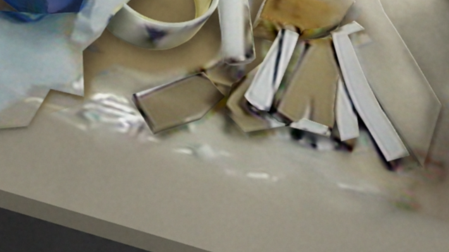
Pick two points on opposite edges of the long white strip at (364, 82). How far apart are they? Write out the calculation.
Real span ≈ 12.2 cm
Endpoints: (344, 25), (392, 160)
Span in pixels = √((392 - 344)² + (160 - 25)²) = 143 px
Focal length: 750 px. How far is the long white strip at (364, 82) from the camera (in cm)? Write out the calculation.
Distance from the camera = focal length × real span / span in pixels = 750 × 12.2 / 143 = 64.0 cm
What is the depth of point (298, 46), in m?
0.631
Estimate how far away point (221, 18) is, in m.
0.605
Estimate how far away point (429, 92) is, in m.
0.636
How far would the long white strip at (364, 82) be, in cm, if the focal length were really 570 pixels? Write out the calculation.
Distance from the camera = focal length × real span / span in pixels = 570 × 12.2 / 143 = 48.6 cm
